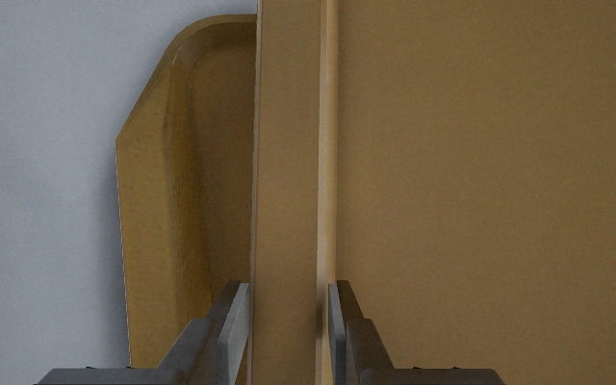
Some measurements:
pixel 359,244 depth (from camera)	0.217 m.
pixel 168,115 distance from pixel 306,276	0.115 m.
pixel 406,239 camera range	0.221 m.
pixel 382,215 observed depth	0.220 m.
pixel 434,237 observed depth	0.223 m.
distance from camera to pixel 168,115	0.244 m.
